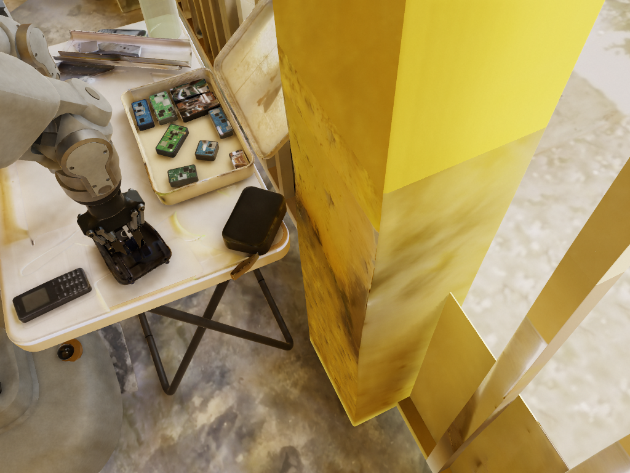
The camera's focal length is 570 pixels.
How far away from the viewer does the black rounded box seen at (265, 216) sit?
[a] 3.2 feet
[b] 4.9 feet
[a] 3.2 feet
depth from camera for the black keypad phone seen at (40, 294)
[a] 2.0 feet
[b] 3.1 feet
[b] 3.1 feet
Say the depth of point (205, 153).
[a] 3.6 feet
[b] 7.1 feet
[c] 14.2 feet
[a] 3.6 feet
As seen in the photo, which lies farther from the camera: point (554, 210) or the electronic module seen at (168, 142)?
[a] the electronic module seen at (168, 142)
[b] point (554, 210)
[b] point (554, 210)
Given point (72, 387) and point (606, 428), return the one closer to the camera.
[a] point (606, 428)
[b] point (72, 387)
[b] point (72, 387)
